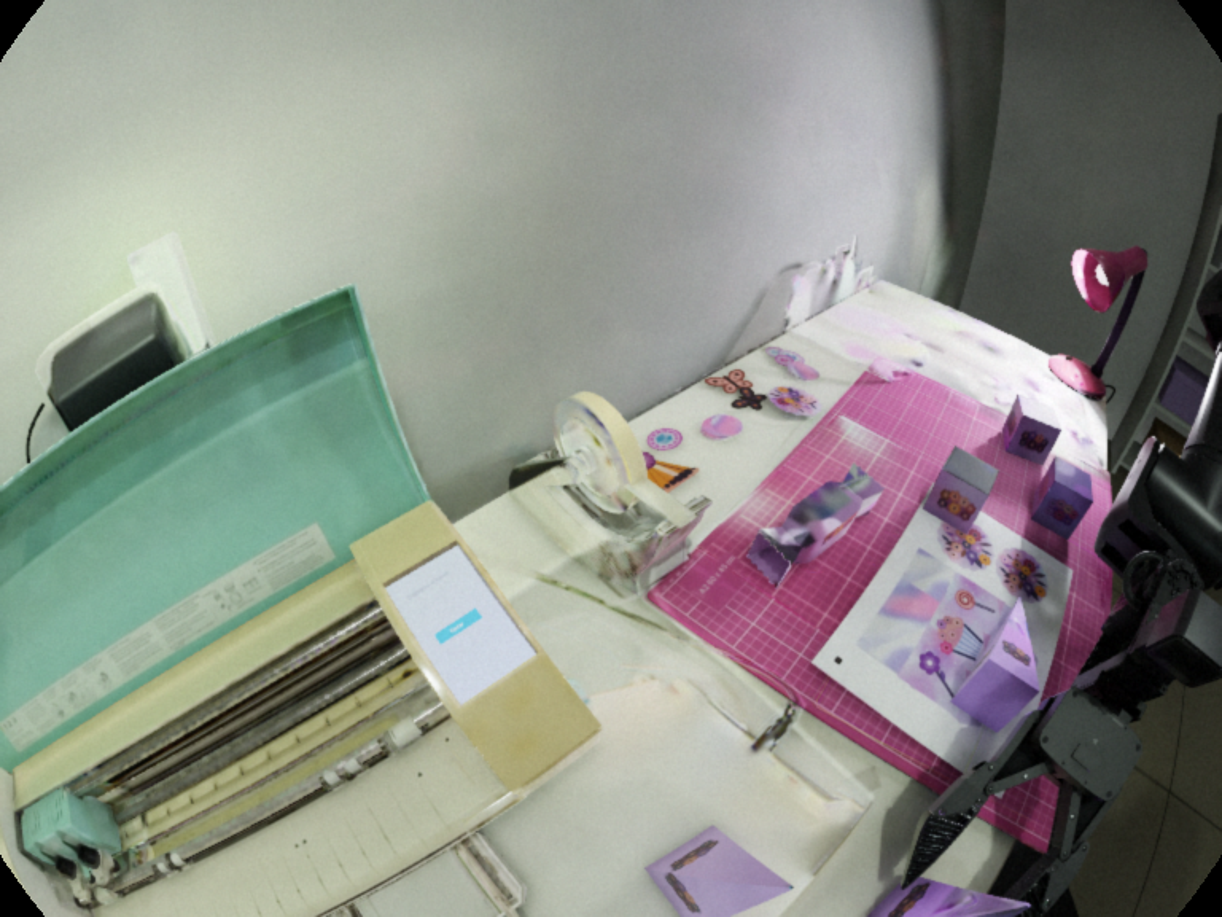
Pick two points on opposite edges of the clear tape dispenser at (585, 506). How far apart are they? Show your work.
Actual size: about 19.5 cm
Opposite edges: (511, 472), (687, 553)
Size in the image = sqrt((687 - 511)^2 + (553 - 472)^2) = 194 px
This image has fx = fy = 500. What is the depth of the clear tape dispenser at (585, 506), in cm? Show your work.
Depth = focal length * actual size / size in the image = 500 * 19.5 / 194 = 50.3 cm
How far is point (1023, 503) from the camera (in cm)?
47.6
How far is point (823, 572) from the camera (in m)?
0.44
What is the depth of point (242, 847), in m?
0.21
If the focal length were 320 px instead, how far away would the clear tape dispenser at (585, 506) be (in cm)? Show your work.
Depth = focal length * actual size / size in the image = 320 * 19.5 / 194 = 32.2 cm
